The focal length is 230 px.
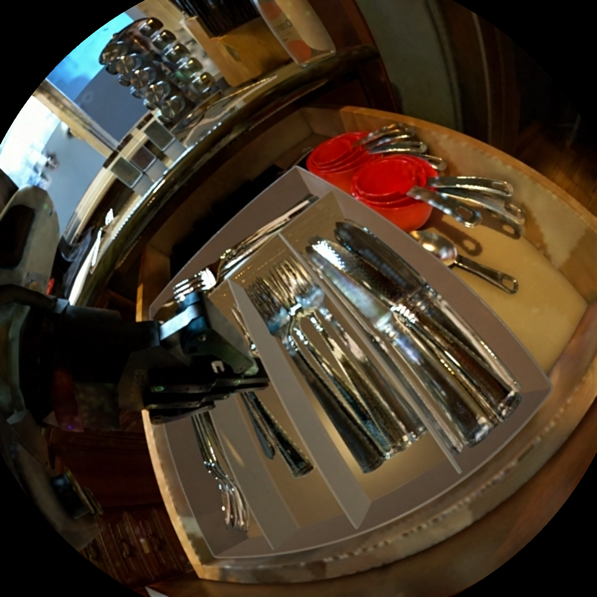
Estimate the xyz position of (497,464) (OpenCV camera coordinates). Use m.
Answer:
(0.106, 0.089, 0.067)

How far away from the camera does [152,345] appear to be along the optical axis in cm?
9.7

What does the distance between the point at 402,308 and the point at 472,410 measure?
8.8 centimetres

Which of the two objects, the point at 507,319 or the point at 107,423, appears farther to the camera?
the point at 507,319

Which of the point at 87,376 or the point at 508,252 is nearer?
the point at 87,376

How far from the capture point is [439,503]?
0.07 metres

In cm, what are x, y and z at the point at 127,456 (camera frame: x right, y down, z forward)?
(-85.1, 78.6, 73.0)

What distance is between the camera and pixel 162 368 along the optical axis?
108 millimetres

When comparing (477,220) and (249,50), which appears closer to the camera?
(477,220)

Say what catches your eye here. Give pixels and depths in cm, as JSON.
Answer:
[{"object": "table knives", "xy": [439, 337], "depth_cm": 13.2}, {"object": "dinner fork", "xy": [372, 401], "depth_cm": 15.3}, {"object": "table knife", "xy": [445, 386], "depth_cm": 12.2}, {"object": "juice bottle", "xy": [302, 44], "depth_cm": 14.9}]

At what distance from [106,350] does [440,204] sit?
22.3cm

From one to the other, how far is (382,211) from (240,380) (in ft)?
0.57

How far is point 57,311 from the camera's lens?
2.72 inches

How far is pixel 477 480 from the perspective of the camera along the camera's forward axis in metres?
0.07

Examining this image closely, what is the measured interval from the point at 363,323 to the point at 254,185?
333 millimetres

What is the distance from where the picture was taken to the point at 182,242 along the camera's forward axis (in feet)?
1.41

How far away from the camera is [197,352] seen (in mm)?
109

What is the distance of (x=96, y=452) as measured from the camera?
60.0 centimetres
